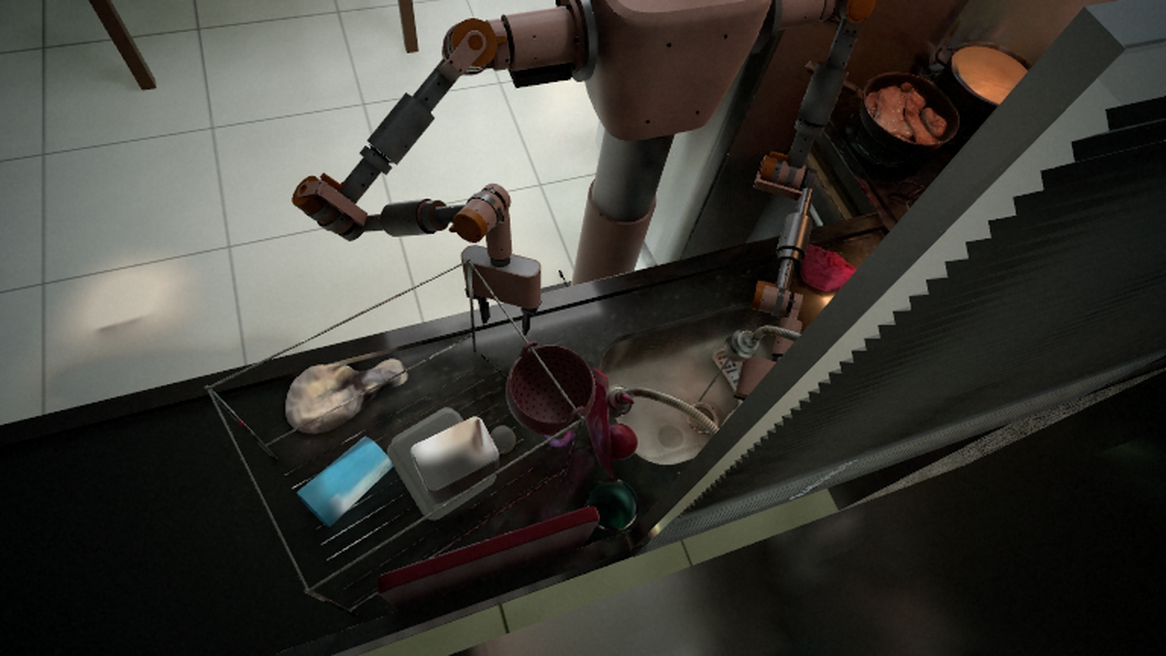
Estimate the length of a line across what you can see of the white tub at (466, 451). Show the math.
Physical span ≈ 13.1 cm
Edges: (420, 477), (493, 441)
Span in pixels = √((493 − 420)² + (477 − 441)²) = 81 px
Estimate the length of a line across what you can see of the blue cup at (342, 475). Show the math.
Physical span ≈ 7.6 cm
Edges: (331, 463), (361, 496)
Span in pixels = √((361 − 331)² + (496 − 463)²) = 45 px
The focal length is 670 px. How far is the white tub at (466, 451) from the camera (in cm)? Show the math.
Distance = focal length × physical span ÷ span in pixels = 670 × 13.1 ÷ 81 = 108.4 cm
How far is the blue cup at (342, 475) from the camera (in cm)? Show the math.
Distance = focal length × physical span ÷ span in pixels = 670 × 7.6 ÷ 45 = 113.2 cm
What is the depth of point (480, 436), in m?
1.141
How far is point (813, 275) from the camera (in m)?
1.538
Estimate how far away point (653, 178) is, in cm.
156.4
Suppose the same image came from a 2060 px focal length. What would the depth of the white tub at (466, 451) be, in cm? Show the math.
Distance = focal length × physical span ÷ span in pixels = 2060 × 13.1 ÷ 81 = 333.2 cm
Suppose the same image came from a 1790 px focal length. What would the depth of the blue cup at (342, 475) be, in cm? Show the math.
Distance = focal length × physical span ÷ span in pixels = 1790 × 7.6 ÷ 45 = 302.3 cm
